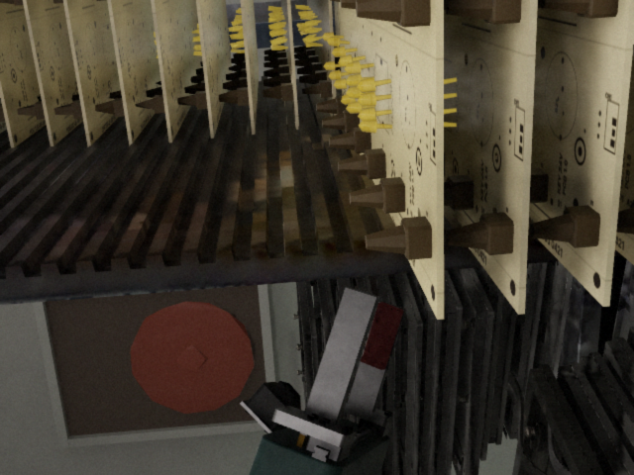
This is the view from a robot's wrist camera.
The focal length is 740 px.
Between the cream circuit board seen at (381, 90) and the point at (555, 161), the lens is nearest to the point at (555, 161).
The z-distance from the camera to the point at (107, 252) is 22.8 cm.
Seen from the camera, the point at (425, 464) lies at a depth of 87.2 cm.
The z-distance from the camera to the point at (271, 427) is 42.1 cm.
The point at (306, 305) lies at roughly 79.7 cm from the camera.
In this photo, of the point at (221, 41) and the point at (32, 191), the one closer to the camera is the point at (32, 191).
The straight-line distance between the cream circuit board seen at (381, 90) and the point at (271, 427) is 24.9 cm.
